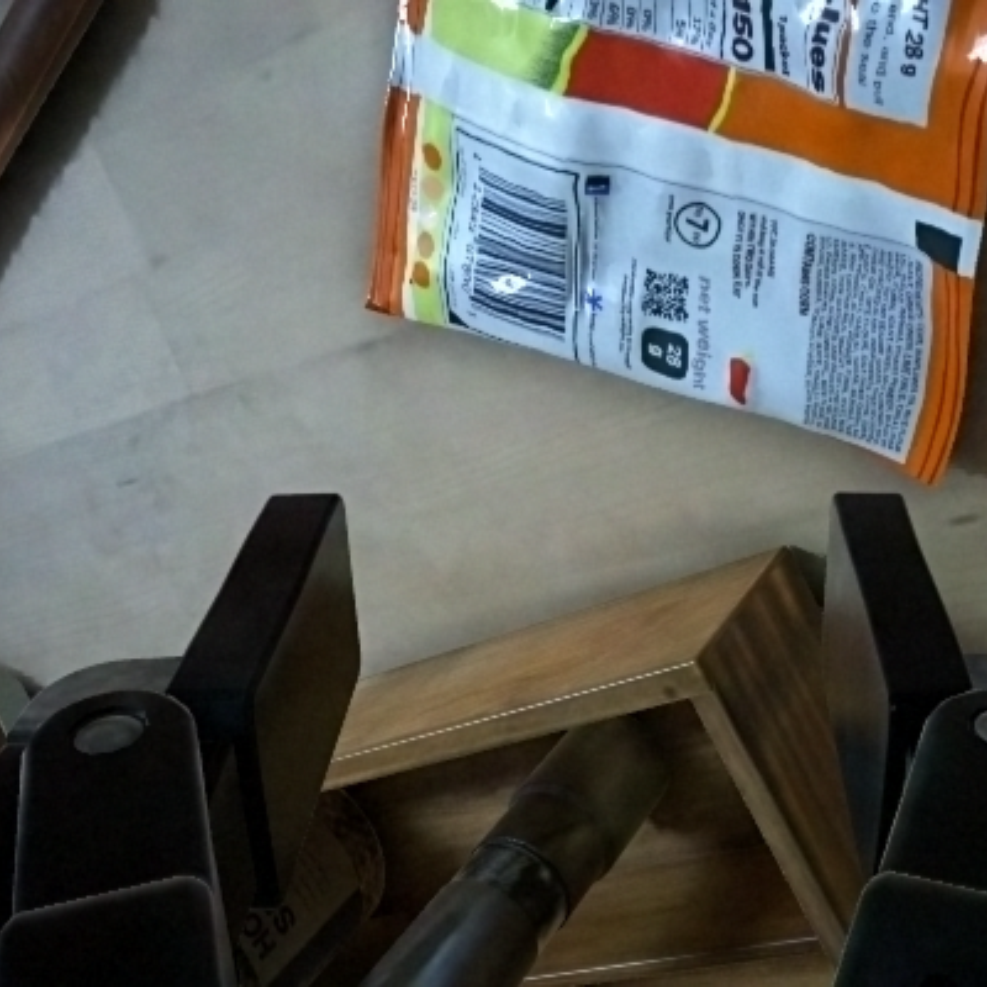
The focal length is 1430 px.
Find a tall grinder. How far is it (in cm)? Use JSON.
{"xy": [546, 822], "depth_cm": 30.7}
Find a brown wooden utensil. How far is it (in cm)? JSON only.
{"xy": [8, 77], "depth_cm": 33.8}
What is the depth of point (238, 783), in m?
0.111
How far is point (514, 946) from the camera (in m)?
0.283
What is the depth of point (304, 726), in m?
0.126
